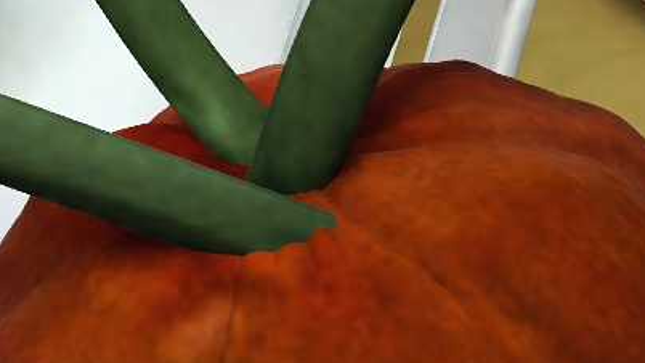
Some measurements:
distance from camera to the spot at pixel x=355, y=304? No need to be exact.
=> 9 centimeters
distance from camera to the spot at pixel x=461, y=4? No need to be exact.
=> 23 centimeters
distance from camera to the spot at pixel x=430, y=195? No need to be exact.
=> 9 centimeters
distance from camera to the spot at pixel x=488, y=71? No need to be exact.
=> 11 centimeters
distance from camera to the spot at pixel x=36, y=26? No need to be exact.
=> 34 centimeters
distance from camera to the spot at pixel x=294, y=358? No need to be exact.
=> 9 centimeters
